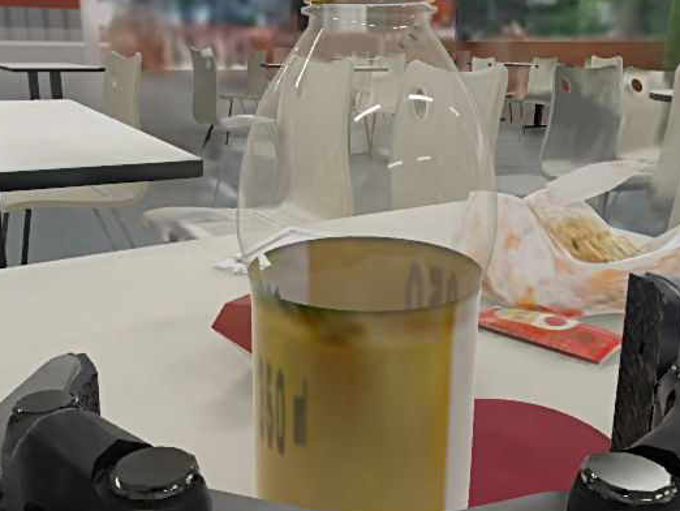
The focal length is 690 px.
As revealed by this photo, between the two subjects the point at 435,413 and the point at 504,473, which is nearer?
the point at 435,413

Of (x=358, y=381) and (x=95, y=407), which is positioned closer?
(x=95, y=407)

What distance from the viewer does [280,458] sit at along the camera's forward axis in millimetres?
164

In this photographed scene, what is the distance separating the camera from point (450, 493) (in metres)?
0.167

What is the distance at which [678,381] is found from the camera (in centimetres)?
8.7

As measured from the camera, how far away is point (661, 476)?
0.061 meters

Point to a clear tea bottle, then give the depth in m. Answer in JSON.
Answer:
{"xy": [373, 340], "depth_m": 0.146}

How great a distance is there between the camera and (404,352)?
14.8 cm

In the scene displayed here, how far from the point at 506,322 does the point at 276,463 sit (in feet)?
0.856

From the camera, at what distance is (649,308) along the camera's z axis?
0.111m

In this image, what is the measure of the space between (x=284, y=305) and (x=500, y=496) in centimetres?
14.6

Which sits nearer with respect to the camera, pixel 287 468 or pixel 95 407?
pixel 95 407

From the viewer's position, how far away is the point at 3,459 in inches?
3.06

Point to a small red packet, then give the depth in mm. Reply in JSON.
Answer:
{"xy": [538, 333], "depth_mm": 387}

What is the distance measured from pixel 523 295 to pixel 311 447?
0.298m

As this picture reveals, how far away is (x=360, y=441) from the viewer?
15.3 centimetres

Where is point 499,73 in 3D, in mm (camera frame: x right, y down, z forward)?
(285, -325, 1241)

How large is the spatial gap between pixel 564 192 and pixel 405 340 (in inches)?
15.73

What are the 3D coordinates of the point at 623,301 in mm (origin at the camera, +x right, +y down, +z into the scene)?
(174, 29, 428)
